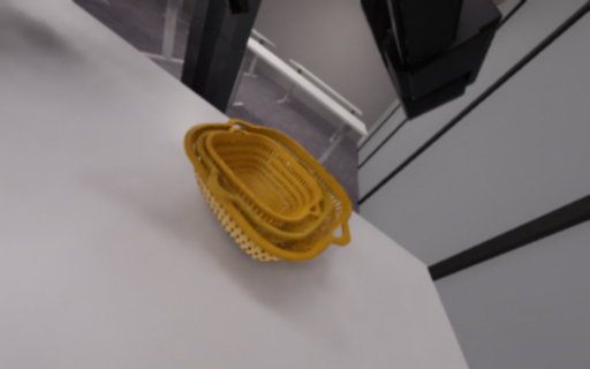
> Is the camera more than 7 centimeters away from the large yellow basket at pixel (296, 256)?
yes
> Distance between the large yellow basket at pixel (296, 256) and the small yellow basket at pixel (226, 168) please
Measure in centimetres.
9.8 centimeters
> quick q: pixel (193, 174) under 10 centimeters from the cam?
no
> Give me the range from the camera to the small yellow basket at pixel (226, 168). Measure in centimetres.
15.6 centimeters
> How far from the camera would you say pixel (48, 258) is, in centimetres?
12.2 centimeters
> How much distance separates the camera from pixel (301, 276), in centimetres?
21.9 centimeters
